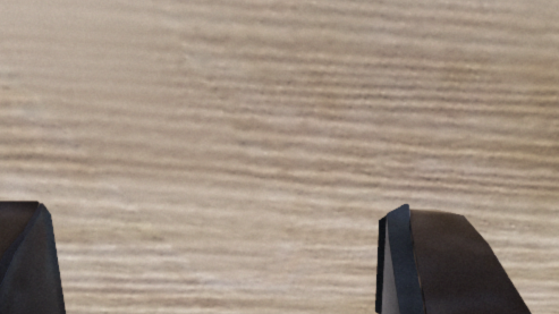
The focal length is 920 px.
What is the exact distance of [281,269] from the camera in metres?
0.280

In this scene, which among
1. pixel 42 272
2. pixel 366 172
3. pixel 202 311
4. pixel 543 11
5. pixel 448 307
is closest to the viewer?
pixel 448 307

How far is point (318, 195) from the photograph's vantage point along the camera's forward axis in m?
0.268

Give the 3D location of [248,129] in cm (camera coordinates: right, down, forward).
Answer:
(-0.9, -0.8, 25.8)

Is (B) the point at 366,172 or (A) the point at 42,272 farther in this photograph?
(B) the point at 366,172

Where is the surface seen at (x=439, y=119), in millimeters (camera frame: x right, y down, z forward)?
(45, -10, 256)

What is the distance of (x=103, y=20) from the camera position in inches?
9.62

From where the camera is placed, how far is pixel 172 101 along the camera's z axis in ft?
0.836

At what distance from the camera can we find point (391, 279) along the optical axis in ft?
0.399

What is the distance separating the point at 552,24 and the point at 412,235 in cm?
13.5

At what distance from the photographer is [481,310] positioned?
0.360 ft

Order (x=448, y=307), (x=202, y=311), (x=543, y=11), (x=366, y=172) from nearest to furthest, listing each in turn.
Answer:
(x=448, y=307), (x=543, y=11), (x=366, y=172), (x=202, y=311)

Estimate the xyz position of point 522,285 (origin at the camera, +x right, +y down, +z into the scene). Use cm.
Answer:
(7.5, 3.9, 28.1)

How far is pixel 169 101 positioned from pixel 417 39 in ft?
0.229

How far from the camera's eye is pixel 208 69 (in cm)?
25.0

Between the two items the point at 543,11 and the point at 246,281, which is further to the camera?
the point at 246,281

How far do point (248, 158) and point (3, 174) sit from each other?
0.070 m

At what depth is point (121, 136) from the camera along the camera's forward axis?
10.24 inches

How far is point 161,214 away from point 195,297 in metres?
0.031

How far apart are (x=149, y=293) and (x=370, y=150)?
0.083 metres

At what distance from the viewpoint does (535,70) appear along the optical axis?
24.8 cm

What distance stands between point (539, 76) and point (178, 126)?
10.0 cm

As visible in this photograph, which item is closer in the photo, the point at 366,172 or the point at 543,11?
the point at 543,11
